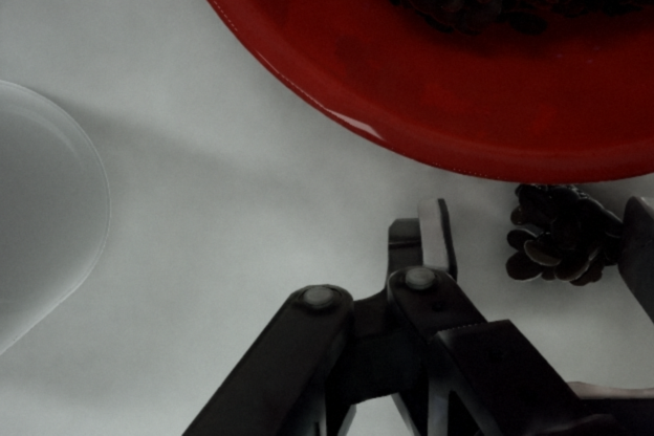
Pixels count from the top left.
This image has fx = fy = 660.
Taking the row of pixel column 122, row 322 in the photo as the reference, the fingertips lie above it.
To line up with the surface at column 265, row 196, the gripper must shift left.
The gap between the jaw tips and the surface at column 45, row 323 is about 14cm.
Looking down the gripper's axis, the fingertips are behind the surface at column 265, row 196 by 2cm.
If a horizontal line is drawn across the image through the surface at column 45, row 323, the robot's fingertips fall above it.
